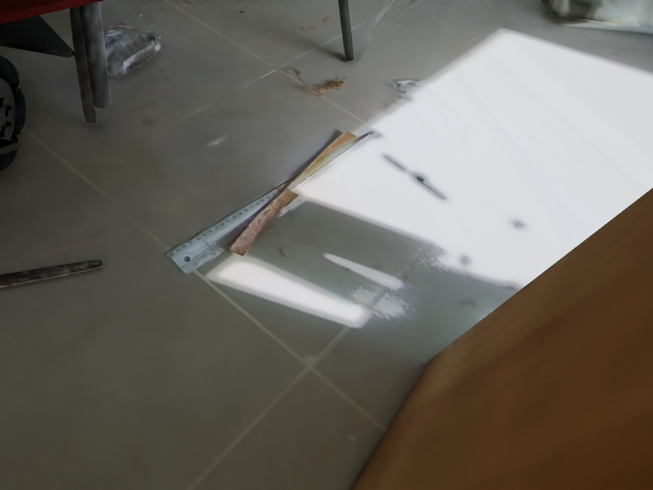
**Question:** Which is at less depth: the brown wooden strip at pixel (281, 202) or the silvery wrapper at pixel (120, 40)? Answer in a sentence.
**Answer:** Of the brown wooden strip at pixel (281, 202) and the silvery wrapper at pixel (120, 40), the lower depth value goes to the brown wooden strip.

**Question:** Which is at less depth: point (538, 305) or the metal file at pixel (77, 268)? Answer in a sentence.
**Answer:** Of point (538, 305) and the metal file at pixel (77, 268), the lower depth value goes to point (538, 305).

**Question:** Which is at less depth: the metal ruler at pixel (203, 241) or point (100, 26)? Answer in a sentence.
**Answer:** Of the metal ruler at pixel (203, 241) and point (100, 26), the lower depth value goes to point (100, 26).

